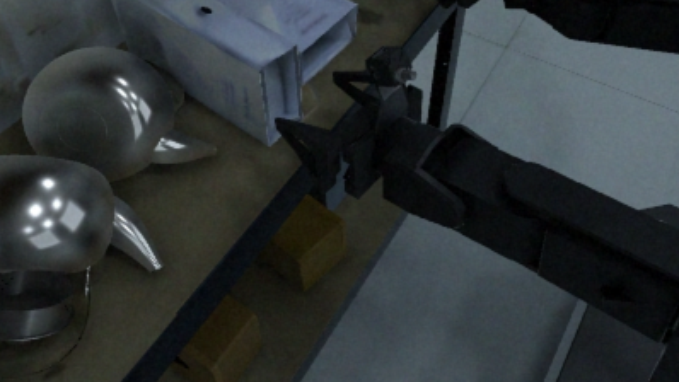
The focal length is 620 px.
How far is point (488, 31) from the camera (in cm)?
173.0
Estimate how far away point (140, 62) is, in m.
0.575
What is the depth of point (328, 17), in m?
0.725
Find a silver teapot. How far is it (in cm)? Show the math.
Pixel: (99, 99)
Edge pixels: (95, 46), (130, 175)
Span in pixels = √((130 - 95)² + (175 - 46)²) = 134 px
True span ≈ 12.0 cm
Distance = focal length · true span / span in pixels = 620 · 12.0 / 134 = 55.5 cm
